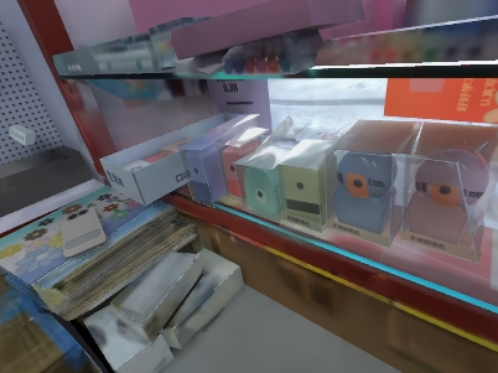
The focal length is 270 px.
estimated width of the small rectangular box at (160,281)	4in
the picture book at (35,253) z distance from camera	20in
